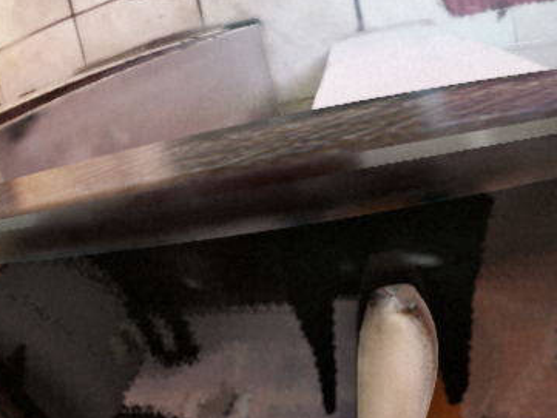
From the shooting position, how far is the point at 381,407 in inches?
3.63

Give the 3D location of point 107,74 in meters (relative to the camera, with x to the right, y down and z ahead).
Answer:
(-0.156, -0.114, 0.348)

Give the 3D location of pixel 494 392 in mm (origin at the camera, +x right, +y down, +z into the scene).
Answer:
(59, 54, 103)

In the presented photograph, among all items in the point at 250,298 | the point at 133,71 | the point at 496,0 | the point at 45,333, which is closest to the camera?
the point at 250,298

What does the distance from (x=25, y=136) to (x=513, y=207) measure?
250 mm

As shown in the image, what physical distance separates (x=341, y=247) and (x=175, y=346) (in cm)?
5.5

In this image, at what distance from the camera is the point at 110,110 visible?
31.4cm

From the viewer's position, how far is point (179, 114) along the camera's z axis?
0.438 meters

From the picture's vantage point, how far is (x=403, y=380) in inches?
3.39

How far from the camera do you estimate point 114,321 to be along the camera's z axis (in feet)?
0.354

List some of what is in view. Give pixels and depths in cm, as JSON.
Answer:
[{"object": "beige handled knife", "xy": [391, 326], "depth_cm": 8.0}]

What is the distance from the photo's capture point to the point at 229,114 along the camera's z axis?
23.39 inches

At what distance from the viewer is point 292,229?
8.6 cm

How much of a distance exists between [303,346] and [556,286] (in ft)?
0.205

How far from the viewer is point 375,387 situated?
0.292 feet

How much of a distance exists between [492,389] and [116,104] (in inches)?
12.63

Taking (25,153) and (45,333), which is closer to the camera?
(45,333)

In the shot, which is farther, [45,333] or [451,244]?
[45,333]
